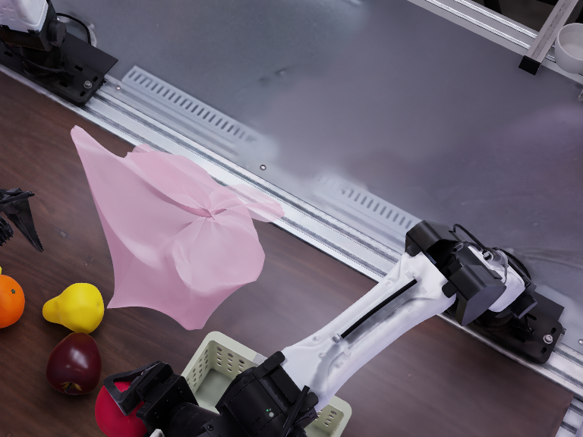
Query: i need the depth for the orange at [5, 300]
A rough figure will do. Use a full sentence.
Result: The orange at [5, 300] sits 120cm from the camera.
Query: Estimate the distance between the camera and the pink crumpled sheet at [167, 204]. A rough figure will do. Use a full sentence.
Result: The distance between the camera and the pink crumpled sheet at [167, 204] comes out to 122cm.
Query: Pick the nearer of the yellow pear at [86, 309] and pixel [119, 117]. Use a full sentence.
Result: Out of the yellow pear at [86, 309] and pixel [119, 117], closest to the camera is the yellow pear at [86, 309].
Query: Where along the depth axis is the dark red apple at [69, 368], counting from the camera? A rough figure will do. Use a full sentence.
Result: The z-distance from the camera to the dark red apple at [69, 368] is 116cm.
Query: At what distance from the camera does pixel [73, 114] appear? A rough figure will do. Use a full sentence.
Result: The distance between the lens and pixel [73, 114] is 144cm.
